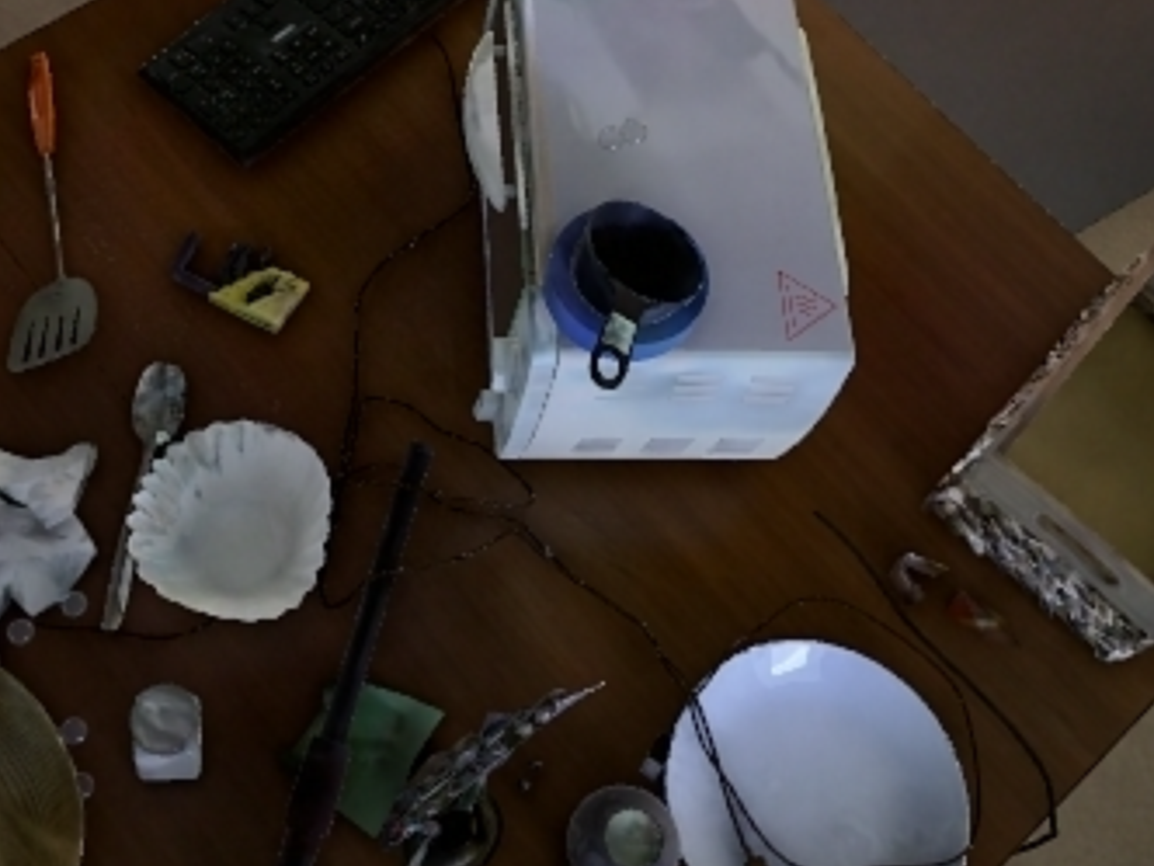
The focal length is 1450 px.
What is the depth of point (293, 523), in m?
1.09
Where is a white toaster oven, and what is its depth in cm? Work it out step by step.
Location: (773, 248)
Endpoints: (483, 210), (833, 197)
Apparent size = √((833 - 483)² + (210 - 197)²) = 350 px
Actual size ≈ 26.7 cm
Distance from the camera = focal length · actual size / apparent size = 1450 · 26.7 / 350 = 110.6 cm
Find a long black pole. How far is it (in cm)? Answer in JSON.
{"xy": [307, 819], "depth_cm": 97.0}
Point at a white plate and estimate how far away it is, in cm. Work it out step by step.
Location: (849, 805)
Endpoints: (668, 803), (966, 803)
Apparent size = 966 - 668 = 298 px
Actual size ≈ 21.9 cm
Distance from the camera = focal length · actual size / apparent size = 1450 · 21.9 / 298 = 106.6 cm
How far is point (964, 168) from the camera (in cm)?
132.1
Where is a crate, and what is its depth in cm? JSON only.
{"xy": [1138, 446], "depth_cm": 120.9}
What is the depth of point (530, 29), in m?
1.08
